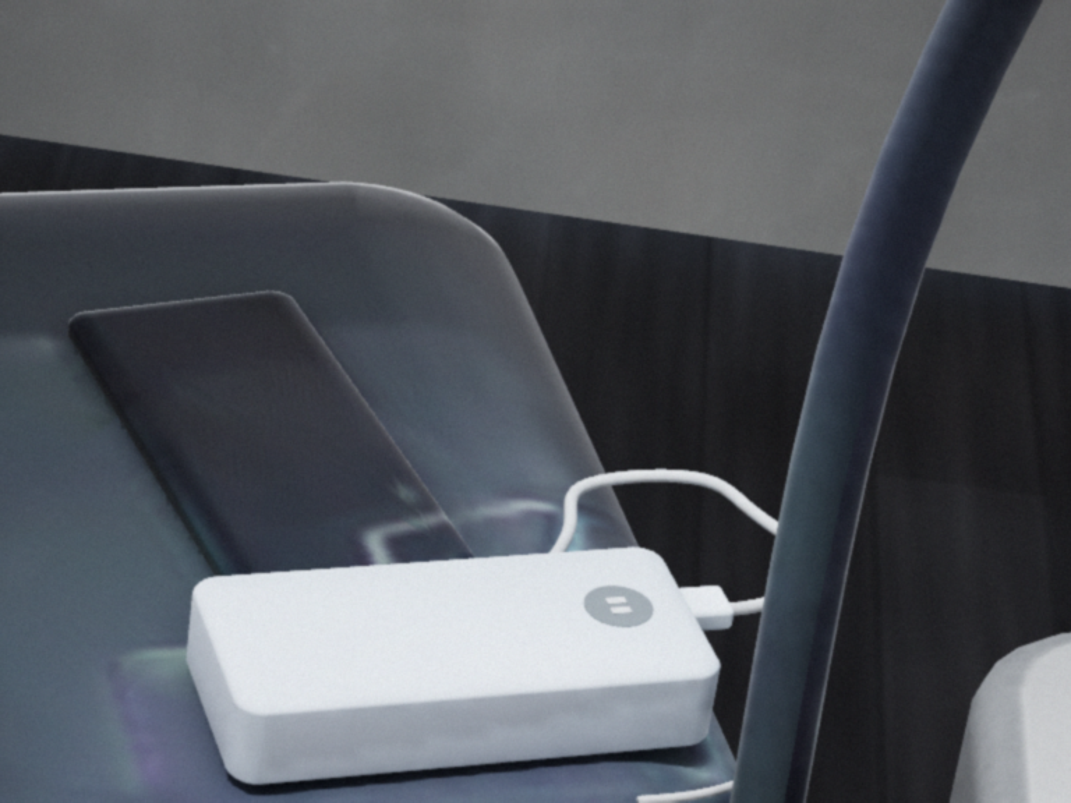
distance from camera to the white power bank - 109.3 cm
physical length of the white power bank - 15.1 cm
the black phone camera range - 120.7 cm
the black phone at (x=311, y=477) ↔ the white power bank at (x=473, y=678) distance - 13.9 cm
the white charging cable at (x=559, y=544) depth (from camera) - 119.8 cm
